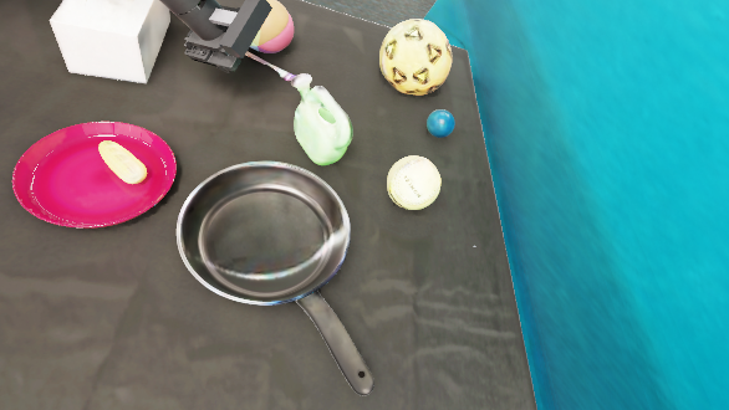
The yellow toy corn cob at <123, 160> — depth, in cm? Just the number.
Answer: 60.4
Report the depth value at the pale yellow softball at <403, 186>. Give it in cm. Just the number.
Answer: 66.1
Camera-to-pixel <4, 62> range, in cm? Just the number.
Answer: 69.5
